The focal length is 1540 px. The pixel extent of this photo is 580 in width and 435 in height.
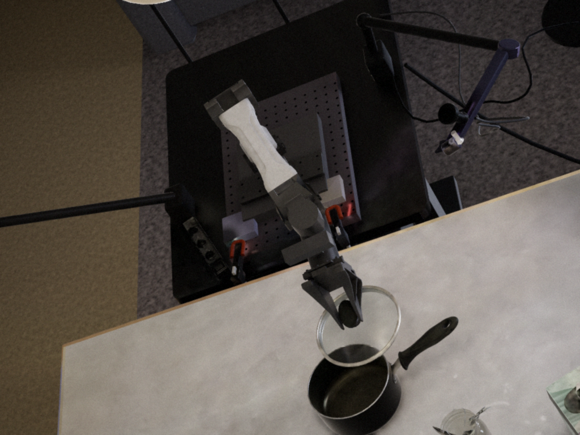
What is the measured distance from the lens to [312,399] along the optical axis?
2.875 meters

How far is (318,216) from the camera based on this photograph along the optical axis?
9.059 feet

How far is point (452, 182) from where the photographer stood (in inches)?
160.92

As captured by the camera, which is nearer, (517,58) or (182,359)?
(182,359)

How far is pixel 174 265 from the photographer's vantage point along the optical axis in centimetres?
338.6

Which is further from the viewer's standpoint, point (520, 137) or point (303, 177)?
point (520, 137)

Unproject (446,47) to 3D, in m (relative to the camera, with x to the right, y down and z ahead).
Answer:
(0.463, -0.505, 4.568)

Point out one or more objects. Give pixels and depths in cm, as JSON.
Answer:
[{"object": "black pot", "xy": [357, 413], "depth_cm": 278.4}]

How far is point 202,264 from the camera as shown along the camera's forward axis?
10.993 ft

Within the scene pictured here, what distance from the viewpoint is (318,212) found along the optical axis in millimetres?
2762

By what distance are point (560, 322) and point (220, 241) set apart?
2.835 ft

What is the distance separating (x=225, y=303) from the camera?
321.2cm

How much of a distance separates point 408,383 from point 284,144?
742 mm

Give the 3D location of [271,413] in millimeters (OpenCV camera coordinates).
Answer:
(-36, 379, 2976)

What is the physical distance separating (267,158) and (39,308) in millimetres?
1912

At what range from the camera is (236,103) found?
2.965 m

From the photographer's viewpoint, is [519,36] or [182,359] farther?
[519,36]

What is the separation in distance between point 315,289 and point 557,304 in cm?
45.6
